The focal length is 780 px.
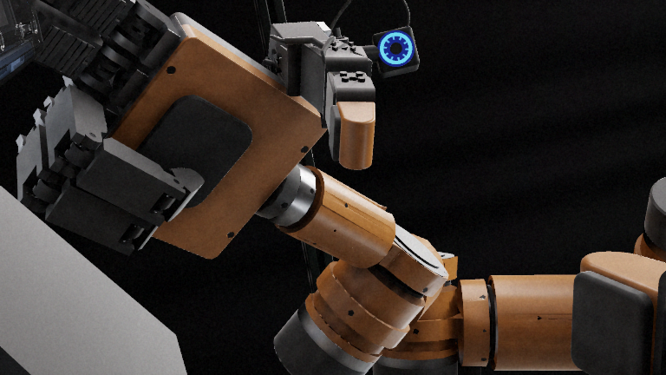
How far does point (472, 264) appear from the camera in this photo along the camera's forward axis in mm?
1637

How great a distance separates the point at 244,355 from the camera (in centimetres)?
154.6

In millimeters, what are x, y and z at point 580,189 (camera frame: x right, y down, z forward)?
(535, 5, 1694)

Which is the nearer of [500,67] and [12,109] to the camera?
[12,109]

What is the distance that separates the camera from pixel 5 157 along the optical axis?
145.1cm

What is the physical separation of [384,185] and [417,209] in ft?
0.278

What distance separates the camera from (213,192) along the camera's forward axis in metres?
0.498

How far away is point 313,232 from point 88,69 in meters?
0.189

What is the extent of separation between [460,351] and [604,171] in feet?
3.006

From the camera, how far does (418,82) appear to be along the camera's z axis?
5.221 ft

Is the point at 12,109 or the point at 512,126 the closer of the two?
the point at 12,109

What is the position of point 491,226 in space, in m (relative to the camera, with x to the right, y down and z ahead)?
(0.338, 0.082, 1.672)

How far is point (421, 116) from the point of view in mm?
1614

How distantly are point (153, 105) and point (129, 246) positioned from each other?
0.263ft

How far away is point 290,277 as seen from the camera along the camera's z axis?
1.586 m

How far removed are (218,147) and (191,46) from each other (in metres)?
0.069

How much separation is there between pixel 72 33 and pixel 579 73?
4.776 feet

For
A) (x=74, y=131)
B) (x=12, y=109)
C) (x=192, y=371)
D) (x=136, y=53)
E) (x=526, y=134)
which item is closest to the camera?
(x=74, y=131)

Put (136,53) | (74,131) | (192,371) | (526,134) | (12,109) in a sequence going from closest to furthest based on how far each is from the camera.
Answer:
(74,131), (136,53), (12,109), (192,371), (526,134)

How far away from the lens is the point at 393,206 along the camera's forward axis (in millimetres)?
1590

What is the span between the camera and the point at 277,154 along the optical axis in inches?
19.72

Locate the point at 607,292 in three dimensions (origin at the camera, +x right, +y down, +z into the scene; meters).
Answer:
(0.057, 0.022, 0.162)

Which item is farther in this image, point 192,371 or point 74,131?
point 192,371
